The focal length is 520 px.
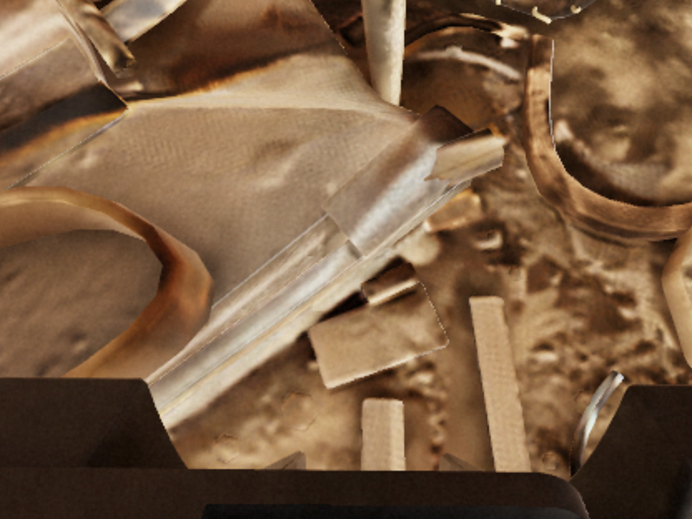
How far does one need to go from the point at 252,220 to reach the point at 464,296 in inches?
3.97

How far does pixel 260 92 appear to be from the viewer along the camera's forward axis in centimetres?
18.3

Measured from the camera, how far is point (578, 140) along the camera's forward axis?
234 mm

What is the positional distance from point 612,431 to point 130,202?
15.1cm

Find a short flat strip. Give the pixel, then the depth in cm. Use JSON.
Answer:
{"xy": [375, 456], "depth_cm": 19.4}

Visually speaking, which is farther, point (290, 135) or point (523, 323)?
point (523, 323)

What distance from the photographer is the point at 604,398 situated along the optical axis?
0.200m

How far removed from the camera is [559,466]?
0.647 ft

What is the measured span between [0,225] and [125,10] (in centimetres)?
8.0

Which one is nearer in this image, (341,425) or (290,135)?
(290,135)

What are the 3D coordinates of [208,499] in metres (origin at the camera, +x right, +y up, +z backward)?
(-0.010, -0.018, -0.039)

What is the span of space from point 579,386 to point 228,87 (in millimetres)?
176

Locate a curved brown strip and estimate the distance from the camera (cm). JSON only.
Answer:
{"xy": [594, 210], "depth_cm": 21.4}

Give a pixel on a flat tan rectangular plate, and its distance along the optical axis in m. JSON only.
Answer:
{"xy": [376, 328], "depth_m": 0.210}

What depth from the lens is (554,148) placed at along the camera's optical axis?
225 millimetres

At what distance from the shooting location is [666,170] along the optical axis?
0.227 m

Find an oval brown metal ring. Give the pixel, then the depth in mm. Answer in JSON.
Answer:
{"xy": [173, 306], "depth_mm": 128}

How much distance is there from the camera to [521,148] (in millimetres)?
232

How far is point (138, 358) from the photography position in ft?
0.432

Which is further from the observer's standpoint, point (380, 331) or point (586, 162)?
point (586, 162)

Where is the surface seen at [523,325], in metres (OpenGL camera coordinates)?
(0.073, -0.027, -0.213)
